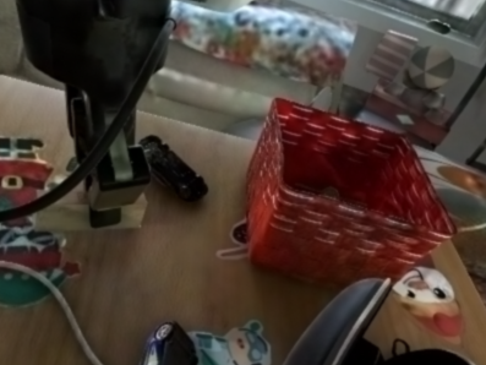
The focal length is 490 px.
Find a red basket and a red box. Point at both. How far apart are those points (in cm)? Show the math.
Red basket: pixel (329, 238), depth ~ 34.9 cm
Red box: pixel (389, 108), depth ~ 170.3 cm
Offset across the image ~ 67.0 cm
Depth offset = 170.3 - 34.9 = 135.4 cm
Total distance = sqrt(offset across the image**2 + depth offset**2) = sqrt(67.0**2 + 135.4**2) = 151.1 cm
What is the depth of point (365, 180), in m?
0.461
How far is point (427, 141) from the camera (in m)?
1.705
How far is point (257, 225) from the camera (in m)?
0.374
